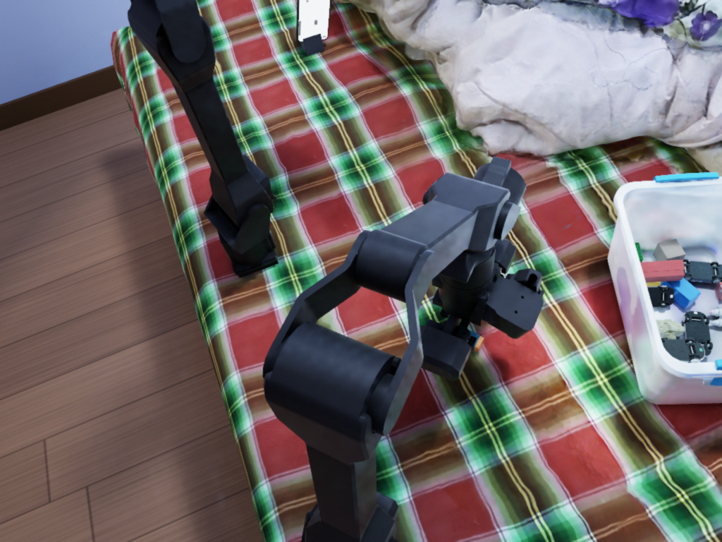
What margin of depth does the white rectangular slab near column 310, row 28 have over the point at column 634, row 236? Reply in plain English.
The distance from the camera to the white rectangular slab near column 310, row 28 exceeds that to the point at column 634, row 236 by 0.307 m.
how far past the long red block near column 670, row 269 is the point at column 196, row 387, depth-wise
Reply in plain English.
Measured from the camera, the point at column 196, row 387 sits behind the long red block near column 670, row 269 by 0.569 m.
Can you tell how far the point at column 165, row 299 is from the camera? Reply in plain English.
The depth at the point at column 165, row 299 is 1.462 m.
